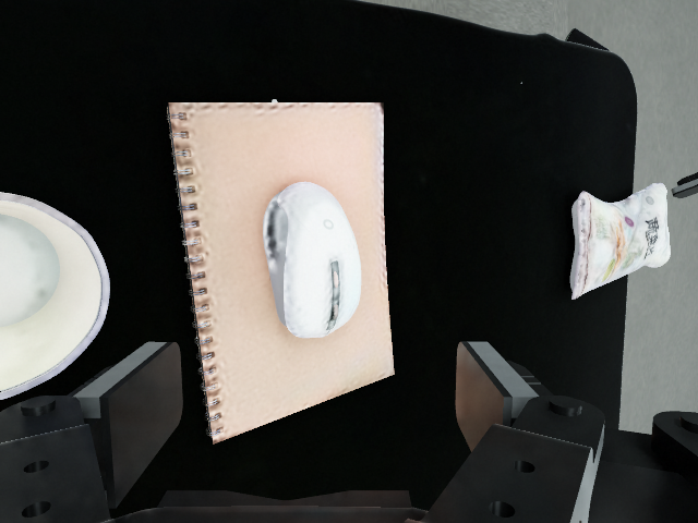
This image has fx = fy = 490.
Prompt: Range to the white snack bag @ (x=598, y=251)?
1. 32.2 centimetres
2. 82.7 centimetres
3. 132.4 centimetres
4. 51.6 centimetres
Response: 4. 51.6 centimetres

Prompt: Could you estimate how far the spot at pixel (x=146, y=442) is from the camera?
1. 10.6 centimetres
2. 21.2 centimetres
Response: 1. 10.6 centimetres

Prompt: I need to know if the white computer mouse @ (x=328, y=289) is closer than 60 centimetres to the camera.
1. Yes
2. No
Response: 1. Yes

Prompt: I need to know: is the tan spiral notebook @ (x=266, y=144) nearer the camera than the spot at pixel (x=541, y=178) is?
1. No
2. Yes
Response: 2. Yes

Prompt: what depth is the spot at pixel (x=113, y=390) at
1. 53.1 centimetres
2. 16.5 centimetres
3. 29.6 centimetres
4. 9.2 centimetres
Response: 4. 9.2 centimetres

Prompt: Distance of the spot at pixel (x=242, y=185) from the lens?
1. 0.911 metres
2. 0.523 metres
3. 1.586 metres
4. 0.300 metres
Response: 4. 0.300 metres

